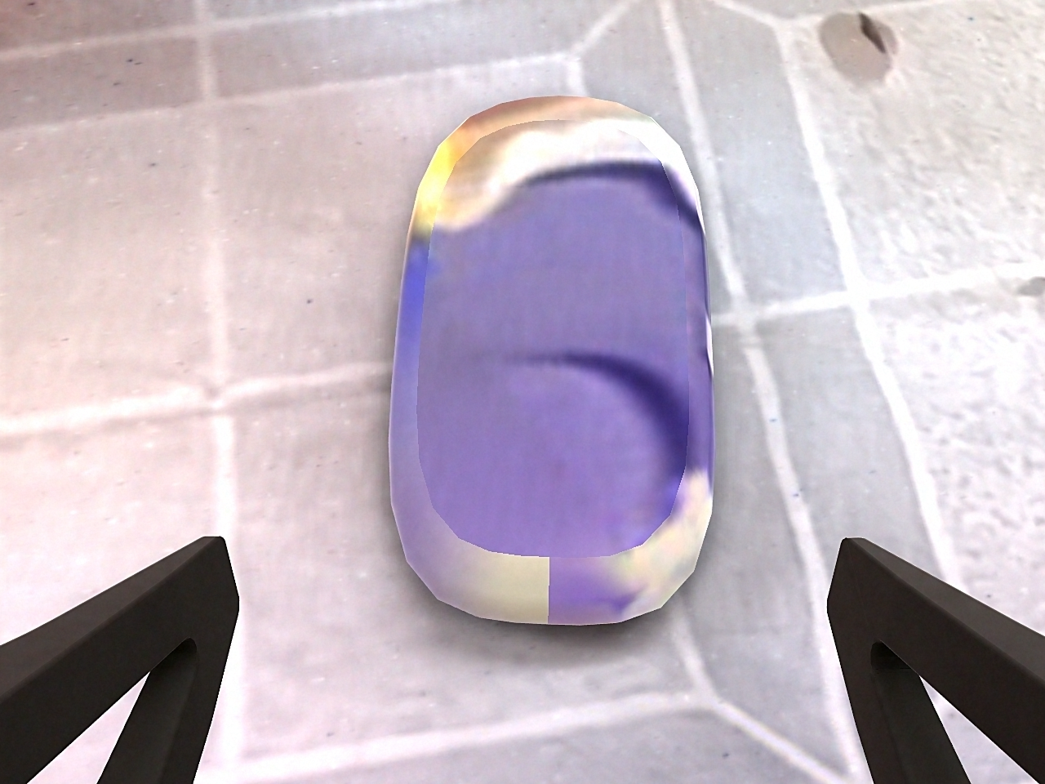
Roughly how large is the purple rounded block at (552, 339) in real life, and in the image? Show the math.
Real span ~ 12.4 cm
Edge pixels: (552, 96), (552, 624)
Span in pixels = 624 - 96 = 528 px
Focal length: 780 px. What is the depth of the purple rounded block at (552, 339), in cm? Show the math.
Distance from the camera = focal length * real span / span in pixels = 780 * 12.4 / 528 = 18.3 cm
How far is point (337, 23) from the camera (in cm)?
23.7
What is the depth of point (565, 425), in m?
0.17
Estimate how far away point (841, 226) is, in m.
0.21
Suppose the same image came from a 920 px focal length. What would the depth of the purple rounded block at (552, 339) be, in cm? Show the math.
Distance from the camera = focal length * real span / span in pixels = 920 * 12.4 / 528 = 21.6 cm
